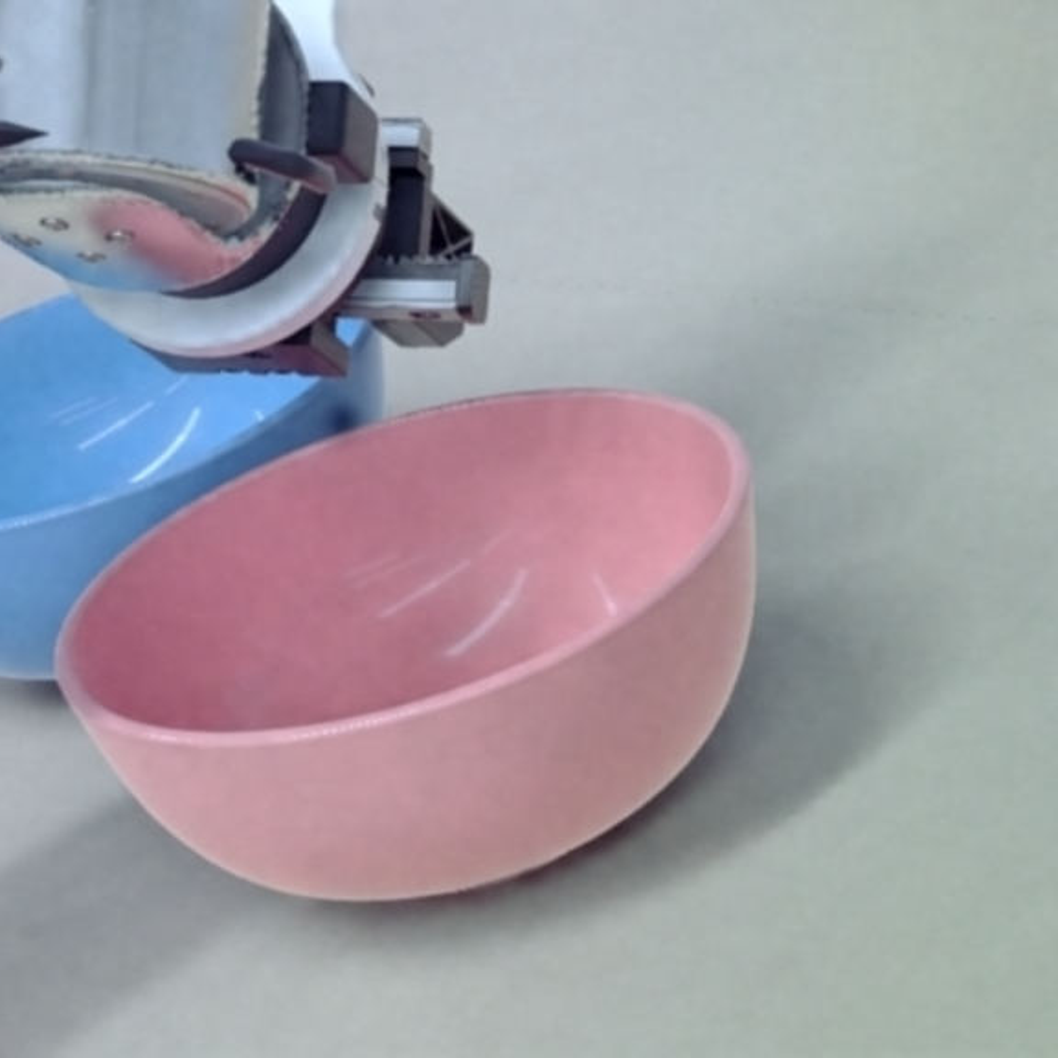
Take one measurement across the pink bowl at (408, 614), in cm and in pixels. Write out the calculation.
Real span: about 12.1 cm
Edge pixels: (108, 761), (754, 546)
Span in the image = sqrt((754 - 108)^2 + (761 - 546)^2) = 681 px
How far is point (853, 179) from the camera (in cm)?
99.9
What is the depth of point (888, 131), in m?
1.021
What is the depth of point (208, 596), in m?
0.790
